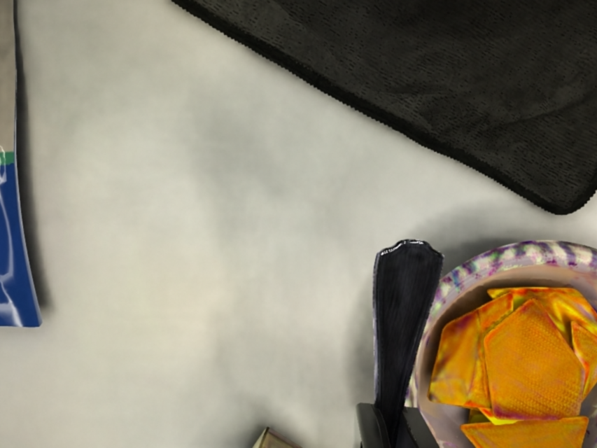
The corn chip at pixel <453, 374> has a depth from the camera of 25 centimeters.
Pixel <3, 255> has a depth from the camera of 25 centimeters.
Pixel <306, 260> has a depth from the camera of 27 centimeters.
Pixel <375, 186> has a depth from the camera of 26 centimeters.
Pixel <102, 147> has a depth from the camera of 26 centimeters.
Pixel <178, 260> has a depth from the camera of 27 centimeters.
